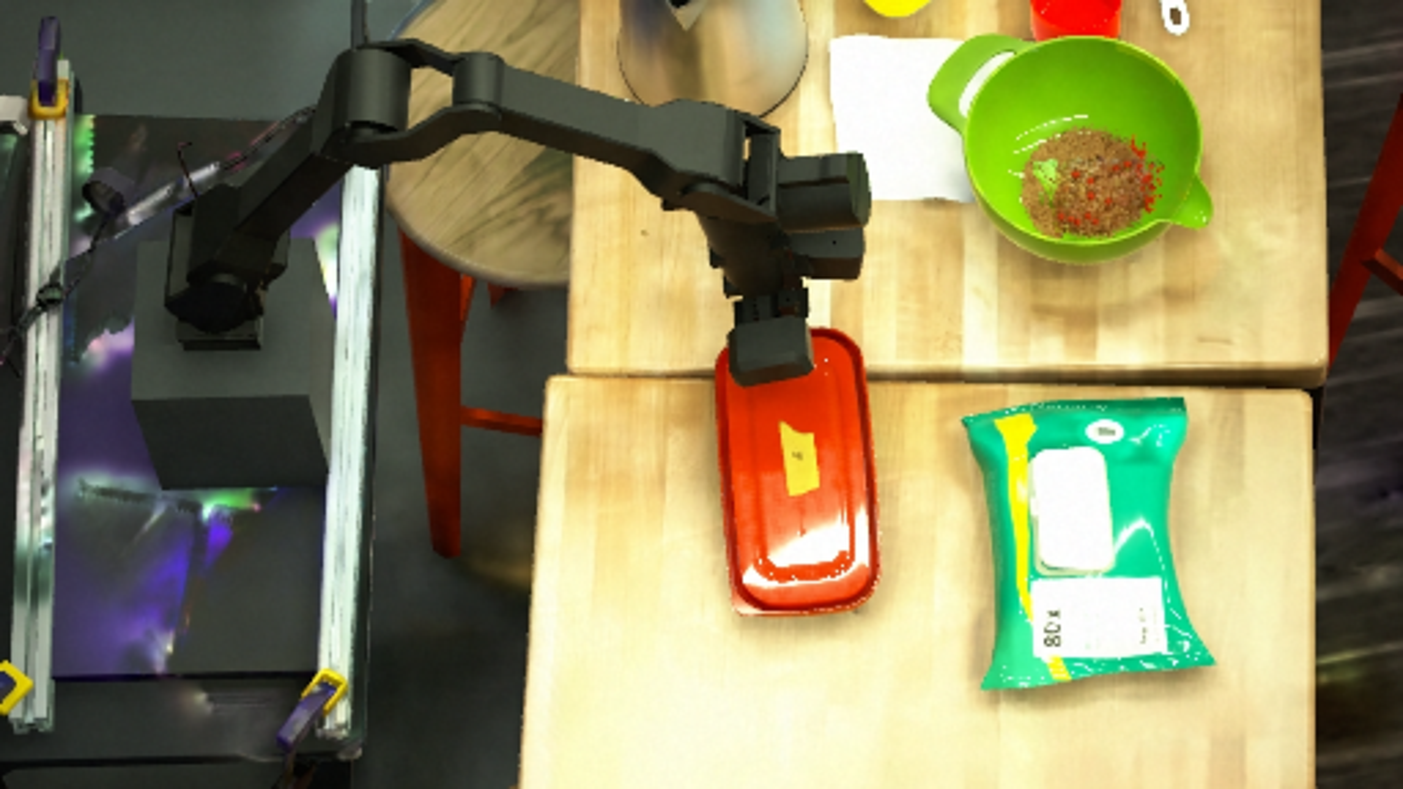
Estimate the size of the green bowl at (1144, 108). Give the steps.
True span: about 18.6 cm
Opposite edges: (967, 176), (1191, 93)
Span in pixels = sqrt((1191 - 967)^2 + (176 - 93)^2) = 239 px
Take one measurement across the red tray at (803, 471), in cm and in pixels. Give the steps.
True span: about 11.7 cm
Opposite edges: (721, 478), (873, 466)
Span in pixels = sqrt((873 - 721)^2 + (478 - 466)^2) = 152 px
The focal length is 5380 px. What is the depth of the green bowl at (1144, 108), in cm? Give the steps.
Distance from the camera = focal length * true span / span in pixels = 5380 * 18.6 / 239 = 418.7 cm
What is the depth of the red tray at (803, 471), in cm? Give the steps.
Distance from the camera = focal length * true span / span in pixels = 5380 * 11.7 / 152 = 414.1 cm
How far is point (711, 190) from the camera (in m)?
3.94
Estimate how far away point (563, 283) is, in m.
4.59
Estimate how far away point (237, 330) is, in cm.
420.8
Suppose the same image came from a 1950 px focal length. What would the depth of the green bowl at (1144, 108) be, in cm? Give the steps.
Distance from the camera = focal length * true span / span in pixels = 1950 * 18.6 / 239 = 151.8 cm
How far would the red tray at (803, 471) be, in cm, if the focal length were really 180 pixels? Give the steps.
Distance from the camera = focal length * true span / span in pixels = 180 * 11.7 / 152 = 13.9 cm
